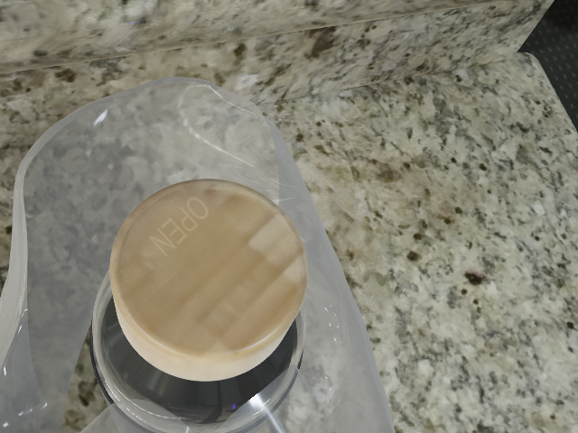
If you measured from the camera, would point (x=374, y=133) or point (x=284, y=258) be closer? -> point (x=284, y=258)
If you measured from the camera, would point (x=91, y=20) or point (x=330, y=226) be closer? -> point (x=91, y=20)
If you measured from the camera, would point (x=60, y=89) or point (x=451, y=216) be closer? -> point (x=60, y=89)
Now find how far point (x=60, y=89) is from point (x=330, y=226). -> ~18 cm
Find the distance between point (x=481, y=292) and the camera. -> ~44 cm
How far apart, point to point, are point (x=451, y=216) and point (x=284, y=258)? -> ~30 cm
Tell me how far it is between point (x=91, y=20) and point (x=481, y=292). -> ~28 cm
